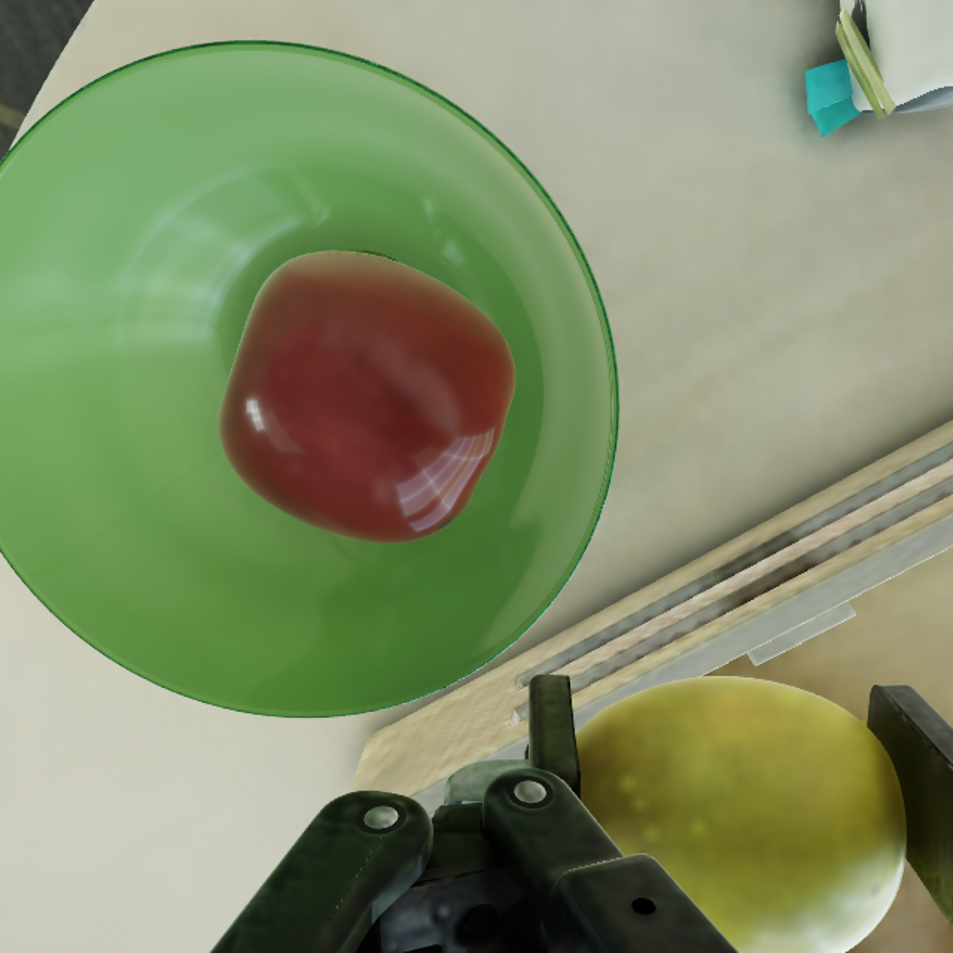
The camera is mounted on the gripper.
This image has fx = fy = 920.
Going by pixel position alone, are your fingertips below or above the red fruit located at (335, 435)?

Below

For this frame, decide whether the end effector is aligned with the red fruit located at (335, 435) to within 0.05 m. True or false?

False

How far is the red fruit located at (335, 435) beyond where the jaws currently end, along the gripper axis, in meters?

0.063 m

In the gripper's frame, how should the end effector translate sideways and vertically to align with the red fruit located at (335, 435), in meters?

0.080 m left / 0.044 m up

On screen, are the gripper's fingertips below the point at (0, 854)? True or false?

False

